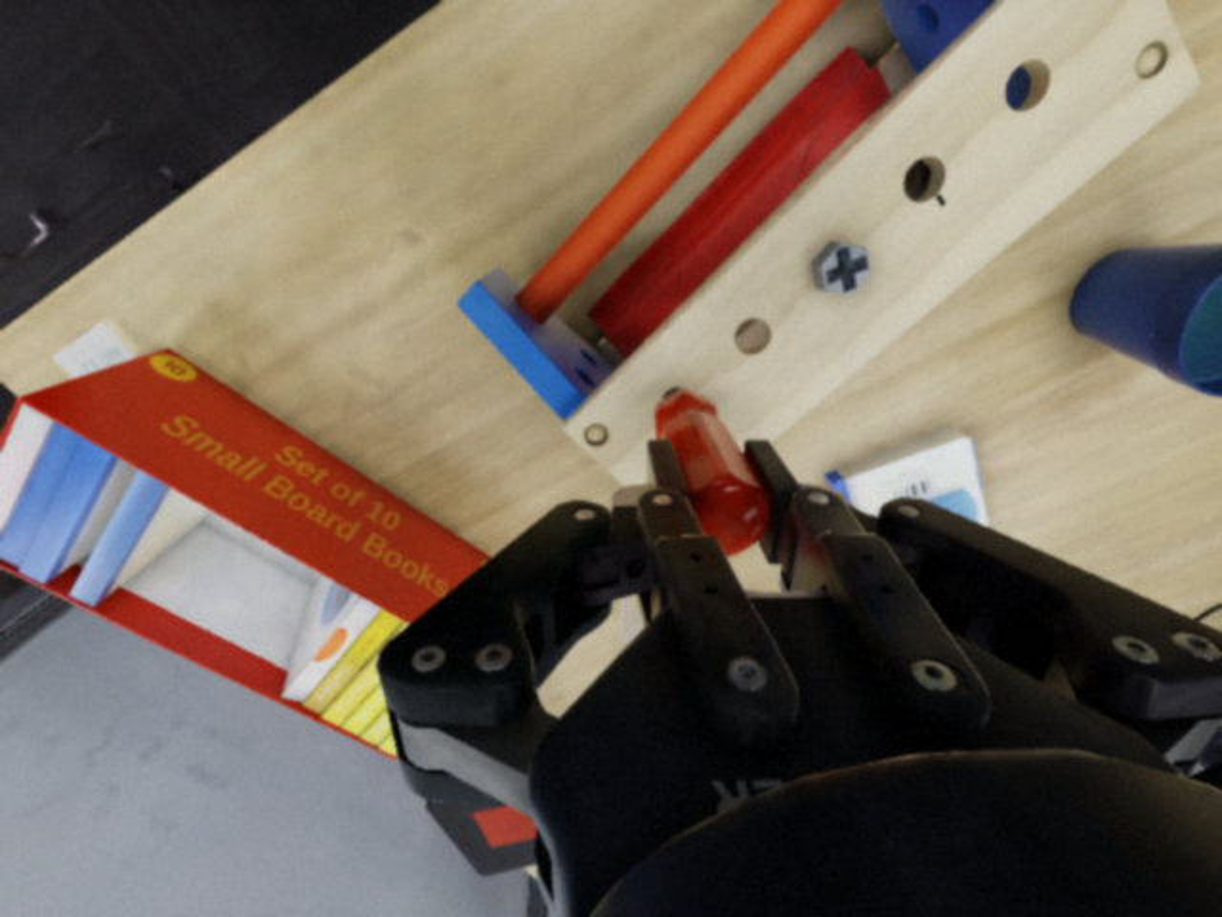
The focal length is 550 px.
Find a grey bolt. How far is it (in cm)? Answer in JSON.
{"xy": [835, 258], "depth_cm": 19.9}
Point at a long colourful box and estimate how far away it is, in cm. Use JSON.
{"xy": [172, 411], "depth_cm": 30.3}
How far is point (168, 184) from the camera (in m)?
1.005
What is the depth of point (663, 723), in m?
0.073
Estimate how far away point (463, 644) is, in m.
0.085
